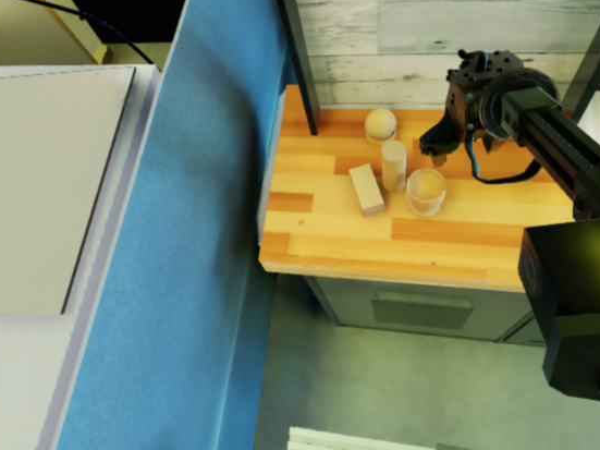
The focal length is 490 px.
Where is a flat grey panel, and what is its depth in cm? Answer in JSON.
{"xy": [26, 126], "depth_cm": 59.1}
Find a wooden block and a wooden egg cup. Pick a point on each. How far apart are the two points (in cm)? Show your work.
Wooden block: at (371, 195), depth ≈ 63.4 cm
Wooden egg cup: at (430, 180), depth ≈ 61.5 cm
Offset across the image ≈ 7.3 cm
Depth offset = 63.4 − 61.5 = 1.9 cm
Distance = √(offset across the image² + depth offset²) = √(7.3² + 1.9²) = 7.5 cm
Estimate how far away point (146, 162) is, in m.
0.543
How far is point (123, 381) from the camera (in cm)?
49.6
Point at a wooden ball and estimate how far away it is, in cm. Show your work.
Position in the image: (379, 118)
Opposite edges: (365, 123), (396, 123)
Span in the image = 396 − 365 = 31 px
True span ≈ 4.2 cm
Depth = focal length × true span ÷ span in the image = 490 × 4.2 ÷ 31 = 66.4 cm
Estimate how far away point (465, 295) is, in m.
0.723
